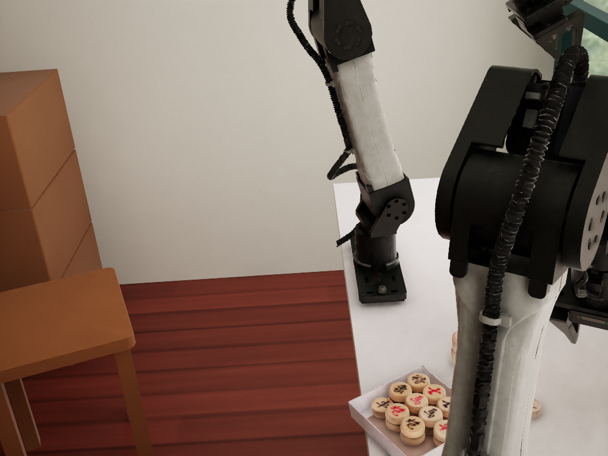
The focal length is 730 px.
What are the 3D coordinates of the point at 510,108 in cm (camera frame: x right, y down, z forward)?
(13.1, -7.5, 45.9)

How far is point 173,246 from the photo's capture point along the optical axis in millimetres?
2484

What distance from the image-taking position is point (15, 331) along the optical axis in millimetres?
1549

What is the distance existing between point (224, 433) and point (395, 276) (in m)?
0.963

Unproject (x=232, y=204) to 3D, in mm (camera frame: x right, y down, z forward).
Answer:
(-238, -78, 2414)

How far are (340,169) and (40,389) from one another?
4.544 ft

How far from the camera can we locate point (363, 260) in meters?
1.096

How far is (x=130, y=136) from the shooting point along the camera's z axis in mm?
2299

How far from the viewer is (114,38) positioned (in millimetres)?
2157

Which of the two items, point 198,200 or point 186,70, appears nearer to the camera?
point 186,70

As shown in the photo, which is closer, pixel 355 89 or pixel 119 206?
pixel 355 89

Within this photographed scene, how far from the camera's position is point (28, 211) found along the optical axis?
191.7 centimetres

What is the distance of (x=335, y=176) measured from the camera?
1061 millimetres

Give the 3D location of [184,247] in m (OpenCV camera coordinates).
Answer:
(-0.410, 0.068, 2.487)

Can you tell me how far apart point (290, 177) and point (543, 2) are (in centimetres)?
147.3

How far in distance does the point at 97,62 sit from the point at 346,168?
1.361m

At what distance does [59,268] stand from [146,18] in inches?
30.43

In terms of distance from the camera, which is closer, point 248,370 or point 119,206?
point 248,370

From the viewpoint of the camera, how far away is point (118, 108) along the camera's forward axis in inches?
88.88

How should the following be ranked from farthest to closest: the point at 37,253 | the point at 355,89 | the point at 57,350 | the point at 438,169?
the point at 438,169
the point at 37,253
the point at 57,350
the point at 355,89

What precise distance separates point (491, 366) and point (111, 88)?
197.5cm

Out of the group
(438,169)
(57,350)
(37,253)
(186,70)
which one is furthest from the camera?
(438,169)

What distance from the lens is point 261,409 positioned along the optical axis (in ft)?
6.320
